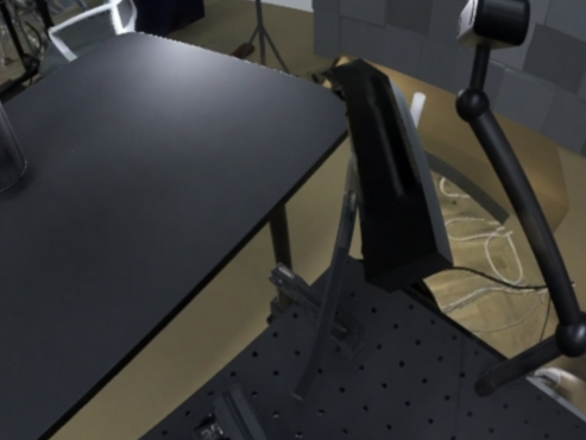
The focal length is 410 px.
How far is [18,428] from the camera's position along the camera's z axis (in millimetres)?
328

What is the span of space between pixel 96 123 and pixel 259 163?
0.323 meters

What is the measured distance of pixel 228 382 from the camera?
15.09 inches

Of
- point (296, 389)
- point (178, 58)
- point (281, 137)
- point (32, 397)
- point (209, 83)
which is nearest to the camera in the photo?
point (296, 389)

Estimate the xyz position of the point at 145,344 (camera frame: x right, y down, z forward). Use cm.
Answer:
(-15.9, 13.9, 42.0)

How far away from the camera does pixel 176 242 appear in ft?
1.624

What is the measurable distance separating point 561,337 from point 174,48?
87.8 cm

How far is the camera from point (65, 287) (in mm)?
447

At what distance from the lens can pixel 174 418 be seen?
35.7 cm

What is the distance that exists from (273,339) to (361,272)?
12.6 cm

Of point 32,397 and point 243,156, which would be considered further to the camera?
point 243,156

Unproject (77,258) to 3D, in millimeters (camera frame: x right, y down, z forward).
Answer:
(-272, 52, 475)

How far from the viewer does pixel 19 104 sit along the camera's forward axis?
72.7 cm

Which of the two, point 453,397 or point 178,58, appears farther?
point 178,58

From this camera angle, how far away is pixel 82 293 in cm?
44.3

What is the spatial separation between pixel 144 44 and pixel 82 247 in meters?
0.592

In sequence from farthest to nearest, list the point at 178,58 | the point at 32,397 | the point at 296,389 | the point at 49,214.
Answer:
1. the point at 178,58
2. the point at 49,214
3. the point at 32,397
4. the point at 296,389

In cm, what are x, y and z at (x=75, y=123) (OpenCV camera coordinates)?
(-39.5, -17.7, 66.6)

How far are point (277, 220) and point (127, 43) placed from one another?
0.561 m

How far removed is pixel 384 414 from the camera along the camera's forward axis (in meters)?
0.362

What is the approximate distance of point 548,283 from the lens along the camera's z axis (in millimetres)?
284

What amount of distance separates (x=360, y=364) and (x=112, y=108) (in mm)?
607

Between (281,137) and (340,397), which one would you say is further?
(281,137)
